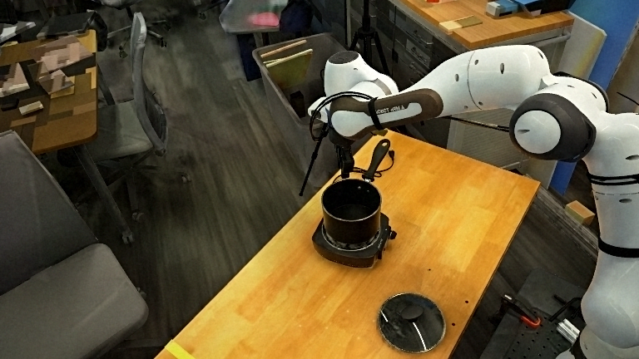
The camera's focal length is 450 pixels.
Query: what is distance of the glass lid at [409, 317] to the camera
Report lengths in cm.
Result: 110 centimetres
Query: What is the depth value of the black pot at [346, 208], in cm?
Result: 134 centimetres
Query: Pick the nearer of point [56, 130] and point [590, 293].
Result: point [590, 293]
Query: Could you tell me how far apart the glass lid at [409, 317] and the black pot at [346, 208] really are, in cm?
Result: 38 centimetres
